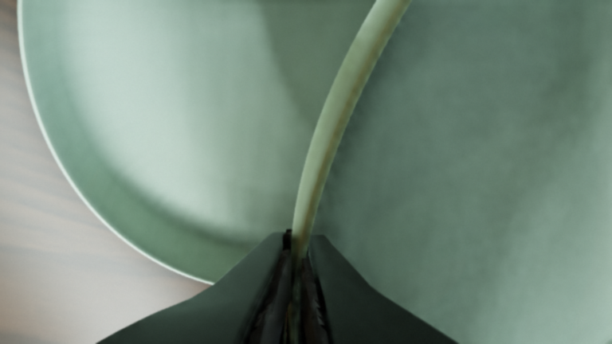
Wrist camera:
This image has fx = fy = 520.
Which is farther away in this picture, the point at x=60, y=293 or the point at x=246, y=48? The point at x=60, y=293 lies farther out.
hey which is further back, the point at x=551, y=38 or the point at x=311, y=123 The point at x=311, y=123 is further away.
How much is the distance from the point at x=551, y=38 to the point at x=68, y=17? About 12.7 cm.
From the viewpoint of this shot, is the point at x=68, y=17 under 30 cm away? yes
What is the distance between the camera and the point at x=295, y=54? Its depth is about 18.1 cm.
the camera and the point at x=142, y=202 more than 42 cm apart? no
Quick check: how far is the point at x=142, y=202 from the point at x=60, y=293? About 6.0 cm, straight-line.
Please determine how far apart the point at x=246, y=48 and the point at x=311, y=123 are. Approximately 3.9 cm.
